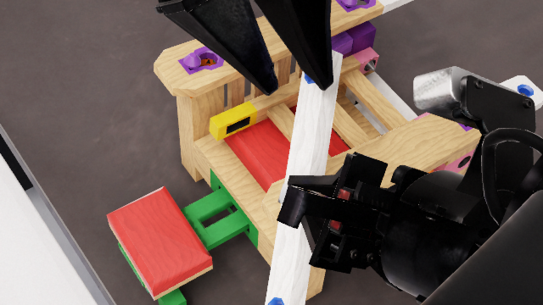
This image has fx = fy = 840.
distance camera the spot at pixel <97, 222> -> 70.2cm
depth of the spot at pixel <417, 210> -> 40.5cm
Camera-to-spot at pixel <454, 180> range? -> 40.3cm
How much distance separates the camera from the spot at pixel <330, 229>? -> 42.1cm
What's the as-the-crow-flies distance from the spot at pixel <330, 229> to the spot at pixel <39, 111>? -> 42.9cm
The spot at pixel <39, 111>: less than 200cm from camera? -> yes
